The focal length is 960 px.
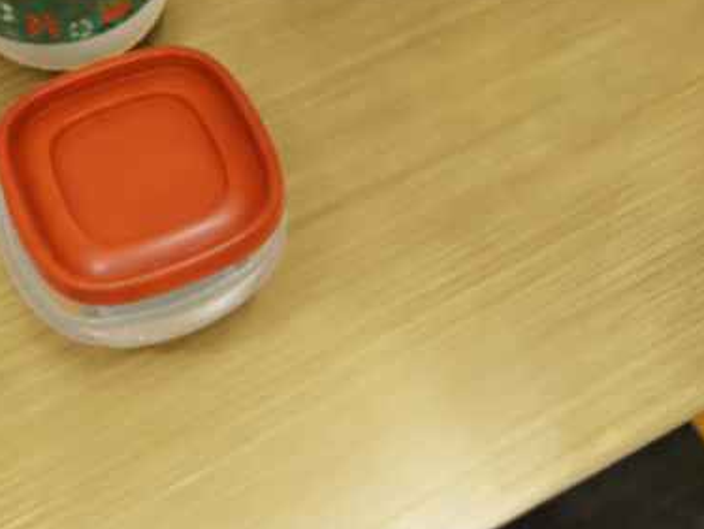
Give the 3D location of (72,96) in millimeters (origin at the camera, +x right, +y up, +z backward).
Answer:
(-124, 74, -424)

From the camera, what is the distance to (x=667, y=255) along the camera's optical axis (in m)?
0.49

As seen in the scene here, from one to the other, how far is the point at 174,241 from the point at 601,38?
0.29 m

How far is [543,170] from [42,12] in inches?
10.35

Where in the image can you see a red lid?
(123, 155)

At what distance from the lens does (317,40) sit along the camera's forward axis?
1.777 ft

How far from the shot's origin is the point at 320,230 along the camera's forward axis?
49.1cm

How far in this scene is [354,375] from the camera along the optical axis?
18.06 inches

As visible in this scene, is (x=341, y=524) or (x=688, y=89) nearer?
(x=341, y=524)

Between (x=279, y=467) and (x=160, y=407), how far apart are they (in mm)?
64

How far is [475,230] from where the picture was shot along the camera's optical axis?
49.6 cm

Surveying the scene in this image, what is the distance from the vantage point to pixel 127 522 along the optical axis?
42.2cm

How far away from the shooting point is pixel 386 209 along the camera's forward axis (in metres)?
0.50

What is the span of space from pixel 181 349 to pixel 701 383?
0.821ft

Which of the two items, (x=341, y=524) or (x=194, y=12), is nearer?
(x=341, y=524)

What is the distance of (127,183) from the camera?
0.40 meters

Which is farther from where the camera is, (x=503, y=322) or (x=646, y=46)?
(x=646, y=46)

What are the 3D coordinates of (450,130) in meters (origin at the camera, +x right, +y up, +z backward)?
(0.052, 0.070, -0.521)
